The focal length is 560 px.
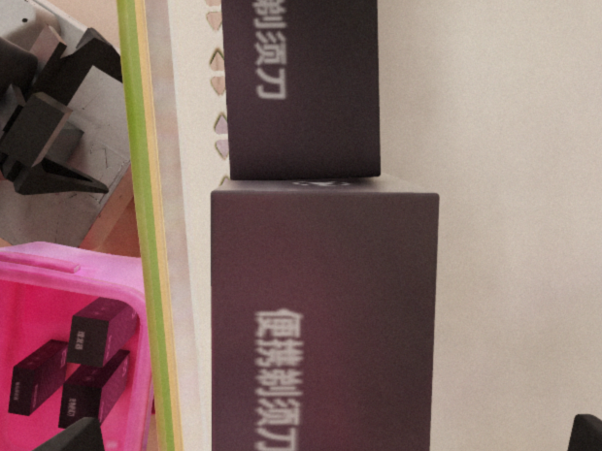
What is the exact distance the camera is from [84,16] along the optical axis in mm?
1490

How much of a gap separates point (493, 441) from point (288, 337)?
173mm

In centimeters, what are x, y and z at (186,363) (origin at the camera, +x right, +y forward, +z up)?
(-4.6, 23.2, -5.5)

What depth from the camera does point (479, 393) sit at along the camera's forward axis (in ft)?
0.780

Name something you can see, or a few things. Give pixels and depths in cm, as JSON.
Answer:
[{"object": "black hair clipper box", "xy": [94, 344], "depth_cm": 97.8}, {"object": "small black shaver box", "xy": [308, 18], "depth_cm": 12.4}]

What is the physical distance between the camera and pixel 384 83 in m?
0.219

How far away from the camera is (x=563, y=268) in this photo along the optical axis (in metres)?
0.229

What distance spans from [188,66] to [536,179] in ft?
0.480

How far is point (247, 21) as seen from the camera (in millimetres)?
123

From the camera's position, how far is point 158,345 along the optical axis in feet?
0.786

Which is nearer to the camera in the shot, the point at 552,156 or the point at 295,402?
the point at 295,402

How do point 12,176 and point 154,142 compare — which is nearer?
point 154,142

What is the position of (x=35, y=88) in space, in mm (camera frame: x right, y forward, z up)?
(-193, 417, 100)

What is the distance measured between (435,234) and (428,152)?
12.5 centimetres

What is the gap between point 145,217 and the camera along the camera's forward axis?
0.237 meters

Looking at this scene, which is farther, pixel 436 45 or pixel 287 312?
pixel 436 45

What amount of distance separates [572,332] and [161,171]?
0.180 meters

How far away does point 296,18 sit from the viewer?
0.124 metres
